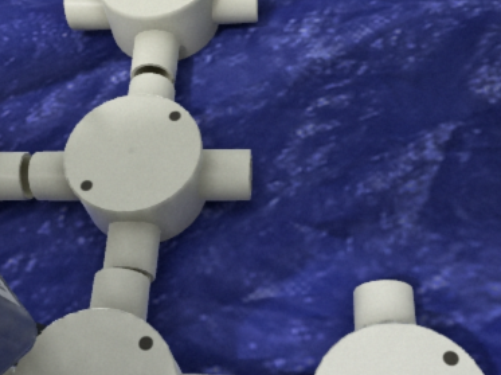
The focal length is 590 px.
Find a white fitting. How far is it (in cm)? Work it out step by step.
Location: (136, 152)
Endpoints: (90, 111), (187, 226)
Apparent size = sqrt((187 - 90)^2 + (226 - 111)^2) = 150 px
Actual size: about 7.3 cm
Depth = focal length * actual size / apparent size = 590 * 7.3 / 150 = 28.7 cm
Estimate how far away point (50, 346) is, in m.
0.229
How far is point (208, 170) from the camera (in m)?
0.276
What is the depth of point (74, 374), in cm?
22.4
